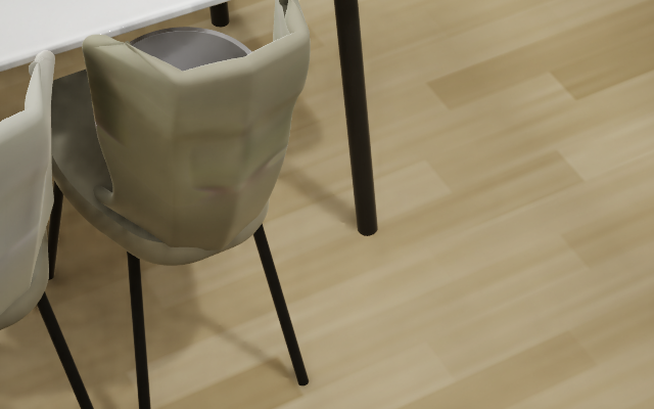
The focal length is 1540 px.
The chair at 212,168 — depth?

2.12 m

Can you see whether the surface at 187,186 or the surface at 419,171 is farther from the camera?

the surface at 419,171

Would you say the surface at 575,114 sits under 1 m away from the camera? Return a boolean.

false

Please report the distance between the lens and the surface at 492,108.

3.19 m

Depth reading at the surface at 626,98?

3.23 m

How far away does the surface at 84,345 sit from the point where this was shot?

2.75 m

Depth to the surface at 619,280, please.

2.90 m

